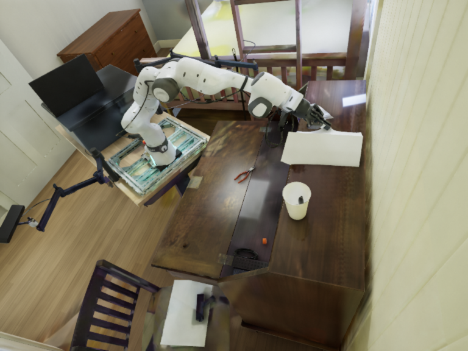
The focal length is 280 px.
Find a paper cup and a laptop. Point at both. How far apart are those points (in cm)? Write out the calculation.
Paper cup: pixel (297, 212), depth ≈ 90.4 cm
Laptop: pixel (59, 91), depth ≈ 171.4 cm
Gap in the image plane ≈ 140.8 cm
Depth gap = 171.4 − 90.4 = 81.0 cm
Distance = √(gap in the image plane² + depth gap²) = √(140.8² + 81.0²) = 162.4 cm
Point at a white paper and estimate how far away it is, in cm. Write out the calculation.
Pixel: (342, 144)
Edges: (284, 145), (361, 147)
Apparent span = √((361 − 284)² + (147 − 145)²) = 77 px
True span ≈ 27.7 cm
Distance = focal length × true span / apparent span = 280 × 27.7 / 77 = 100.7 cm
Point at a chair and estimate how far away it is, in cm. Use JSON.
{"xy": [154, 322], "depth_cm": 140.8}
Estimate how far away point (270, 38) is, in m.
2.315
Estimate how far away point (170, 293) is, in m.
1.486
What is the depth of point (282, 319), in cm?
128.8
